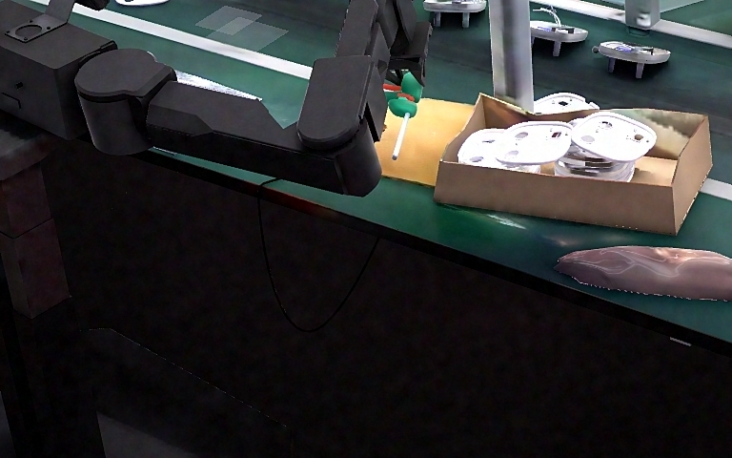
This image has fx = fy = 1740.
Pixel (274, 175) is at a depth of 7.6 feet.
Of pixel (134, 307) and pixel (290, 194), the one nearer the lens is pixel (290, 194).
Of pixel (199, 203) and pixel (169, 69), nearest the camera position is pixel (169, 69).
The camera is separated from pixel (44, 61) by 8.1 feet.
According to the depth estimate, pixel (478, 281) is 12.1 feet from the camera.
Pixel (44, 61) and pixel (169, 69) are 0.6 feet apart.
